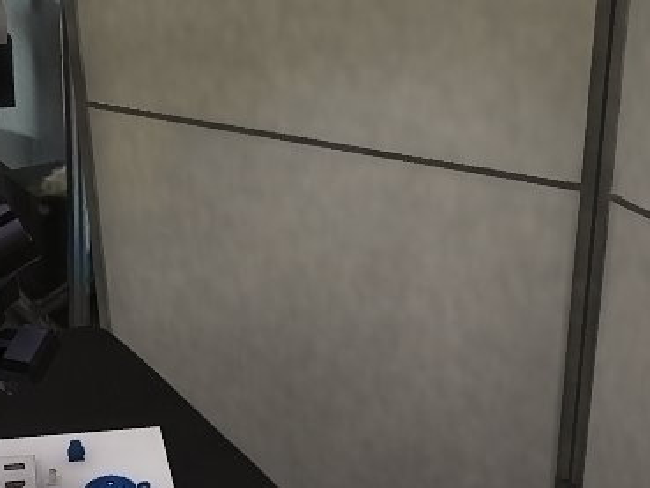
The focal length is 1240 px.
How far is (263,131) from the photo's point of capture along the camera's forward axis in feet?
7.050

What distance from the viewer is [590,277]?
6.520 ft

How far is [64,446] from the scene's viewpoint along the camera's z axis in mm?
1559

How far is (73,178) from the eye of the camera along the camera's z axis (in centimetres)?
299.1

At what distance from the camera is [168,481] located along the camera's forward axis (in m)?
1.505

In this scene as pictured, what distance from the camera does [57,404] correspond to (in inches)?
65.31

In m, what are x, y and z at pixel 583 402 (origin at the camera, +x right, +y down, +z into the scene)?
(0.434, 0.266, 2.088)

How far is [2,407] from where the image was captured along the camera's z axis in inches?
64.67

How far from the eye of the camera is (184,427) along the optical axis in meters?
1.628

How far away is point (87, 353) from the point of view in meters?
1.787
